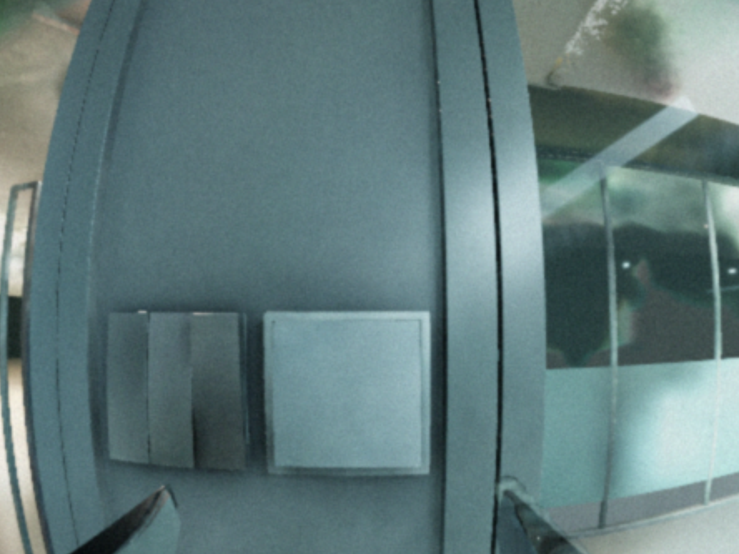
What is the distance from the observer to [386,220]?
244 millimetres

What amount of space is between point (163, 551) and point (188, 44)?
294 millimetres

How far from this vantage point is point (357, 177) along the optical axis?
247mm

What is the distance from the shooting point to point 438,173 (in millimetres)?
248

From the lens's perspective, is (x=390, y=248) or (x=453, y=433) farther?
(x=390, y=248)

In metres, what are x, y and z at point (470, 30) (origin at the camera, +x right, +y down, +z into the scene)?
(0.061, -0.156, 0.249)

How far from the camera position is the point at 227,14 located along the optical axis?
0.264 m

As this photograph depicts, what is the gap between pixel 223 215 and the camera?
245 mm

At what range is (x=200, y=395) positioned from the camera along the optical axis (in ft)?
0.730

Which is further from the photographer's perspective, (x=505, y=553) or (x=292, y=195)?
(x=292, y=195)

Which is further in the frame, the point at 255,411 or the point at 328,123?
the point at 328,123

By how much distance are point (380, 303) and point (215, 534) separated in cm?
16.8

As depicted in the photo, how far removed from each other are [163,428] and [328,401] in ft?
0.312

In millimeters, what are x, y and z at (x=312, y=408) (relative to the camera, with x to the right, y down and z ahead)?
(-29, 66, 217)

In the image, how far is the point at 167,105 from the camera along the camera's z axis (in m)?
0.255

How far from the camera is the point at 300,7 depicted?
26.4 centimetres

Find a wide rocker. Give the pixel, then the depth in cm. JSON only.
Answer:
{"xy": [333, 381], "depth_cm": 22.0}

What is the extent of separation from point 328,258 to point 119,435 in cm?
15.8
